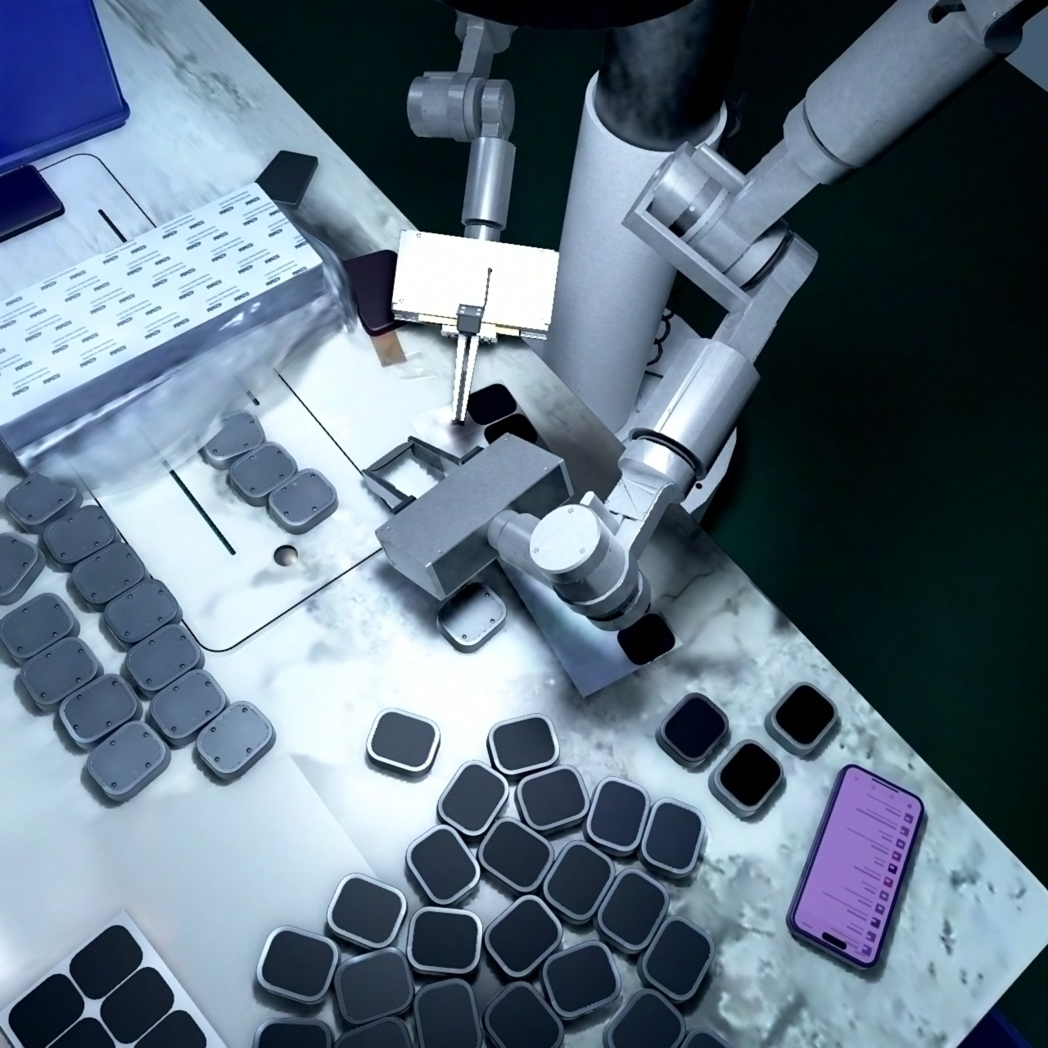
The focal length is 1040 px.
closer: the black-topped case located at (x=578, y=880) or the white printed pack located at (x=196, y=351) = black-topped case
